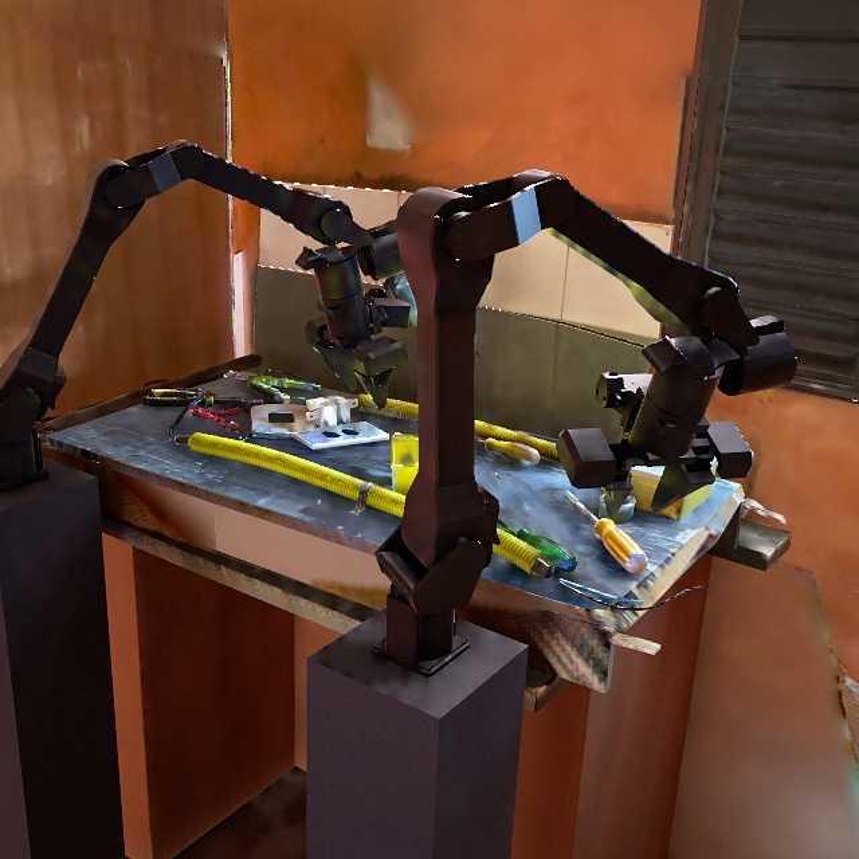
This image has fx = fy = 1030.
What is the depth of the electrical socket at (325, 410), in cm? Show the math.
True size ≈ 6.2 cm
Edge pixels: (306, 410), (350, 410)
Size in the image = 350 - 306 = 44 px
Distance = focal length × true size / size in the image = 1030 × 6.2 / 44 = 145.1 cm
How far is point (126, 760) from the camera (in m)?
1.83
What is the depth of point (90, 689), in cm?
131.1
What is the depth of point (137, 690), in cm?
174.9
